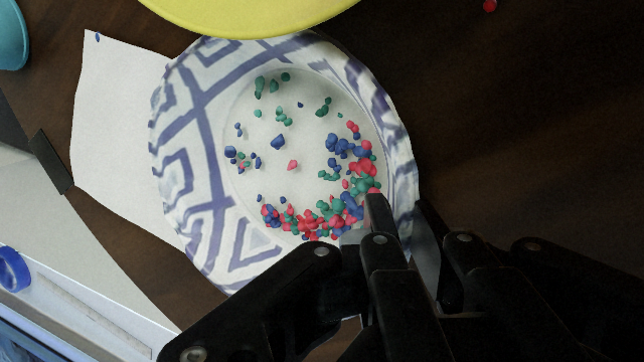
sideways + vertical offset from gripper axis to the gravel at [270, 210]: left 57 millimeters and down 27 millimeters
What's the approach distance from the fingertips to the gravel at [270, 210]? 62 millimeters
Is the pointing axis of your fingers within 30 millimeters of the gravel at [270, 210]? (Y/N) N
